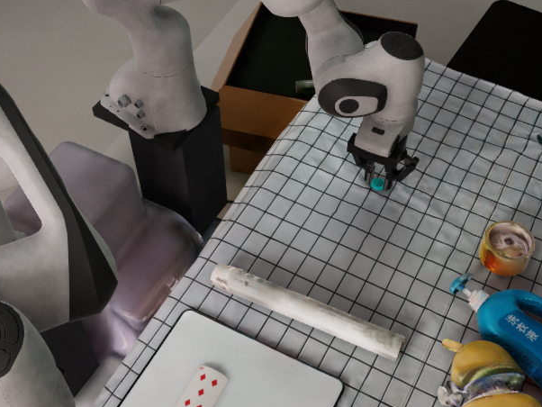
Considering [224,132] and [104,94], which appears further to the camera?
[224,132]

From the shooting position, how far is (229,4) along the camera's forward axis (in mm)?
2814

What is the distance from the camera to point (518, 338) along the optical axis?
3.828 feet

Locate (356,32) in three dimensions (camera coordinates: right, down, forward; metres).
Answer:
(0.144, -0.288, 1.240)

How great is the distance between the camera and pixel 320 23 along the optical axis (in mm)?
1203

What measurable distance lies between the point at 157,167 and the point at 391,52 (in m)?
0.65

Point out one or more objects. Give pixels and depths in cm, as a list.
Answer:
- playing card (198, 391): 116.6 cm
- whiteboard (279, 386): 117.7 cm
- yellow tape roll (489, 261): 129.9 cm
- yellow plush toy (474, 370): 112.2 cm

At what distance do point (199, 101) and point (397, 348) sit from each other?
64.6 cm

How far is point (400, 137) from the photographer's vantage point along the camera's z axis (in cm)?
125.3

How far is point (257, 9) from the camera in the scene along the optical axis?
2219 mm

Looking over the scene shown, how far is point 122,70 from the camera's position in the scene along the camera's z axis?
1.50 m

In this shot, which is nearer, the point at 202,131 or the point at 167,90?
the point at 167,90

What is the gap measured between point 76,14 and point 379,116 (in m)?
1.88

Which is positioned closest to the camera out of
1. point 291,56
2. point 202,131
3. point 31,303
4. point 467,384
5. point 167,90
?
point 31,303

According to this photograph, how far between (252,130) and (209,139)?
324mm

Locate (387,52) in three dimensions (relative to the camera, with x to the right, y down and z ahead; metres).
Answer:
(0.182, -0.235, 1.145)

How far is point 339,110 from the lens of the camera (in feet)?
3.90

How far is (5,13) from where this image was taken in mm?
2786
